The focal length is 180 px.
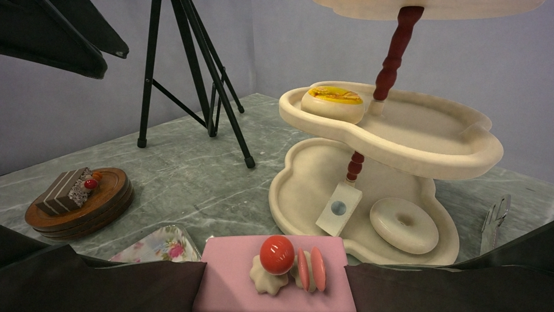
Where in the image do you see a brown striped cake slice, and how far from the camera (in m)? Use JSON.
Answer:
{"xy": [64, 200], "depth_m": 0.229}

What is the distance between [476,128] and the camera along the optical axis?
0.17 metres

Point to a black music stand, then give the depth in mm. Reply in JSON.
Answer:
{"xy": [197, 27], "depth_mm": 283}

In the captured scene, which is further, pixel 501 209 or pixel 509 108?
pixel 509 108

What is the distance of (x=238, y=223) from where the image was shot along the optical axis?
25.6 centimetres

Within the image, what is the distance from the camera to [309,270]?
6.9cm

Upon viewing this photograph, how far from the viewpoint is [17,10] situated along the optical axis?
0.293 ft

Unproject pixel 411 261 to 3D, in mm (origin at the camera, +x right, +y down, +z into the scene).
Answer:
(158, 123, 208)

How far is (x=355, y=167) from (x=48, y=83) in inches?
24.73

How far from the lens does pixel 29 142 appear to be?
388mm

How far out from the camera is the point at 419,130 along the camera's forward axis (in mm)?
198

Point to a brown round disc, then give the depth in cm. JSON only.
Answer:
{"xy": [109, 181], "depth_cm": 28.4}

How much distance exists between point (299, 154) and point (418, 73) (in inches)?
12.71

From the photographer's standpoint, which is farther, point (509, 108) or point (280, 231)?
point (509, 108)

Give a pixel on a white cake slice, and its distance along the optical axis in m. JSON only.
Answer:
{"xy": [346, 203], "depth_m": 0.216}

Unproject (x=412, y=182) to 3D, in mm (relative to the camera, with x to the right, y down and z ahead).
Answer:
(234, 46, 307)

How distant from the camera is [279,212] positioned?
0.24 meters

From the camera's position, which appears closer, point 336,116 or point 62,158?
point 336,116

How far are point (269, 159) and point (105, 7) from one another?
0.48 meters

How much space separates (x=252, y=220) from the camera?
260 millimetres

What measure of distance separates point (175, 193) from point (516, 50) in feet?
2.05

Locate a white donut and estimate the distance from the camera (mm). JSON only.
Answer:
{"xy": [387, 223], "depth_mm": 218}
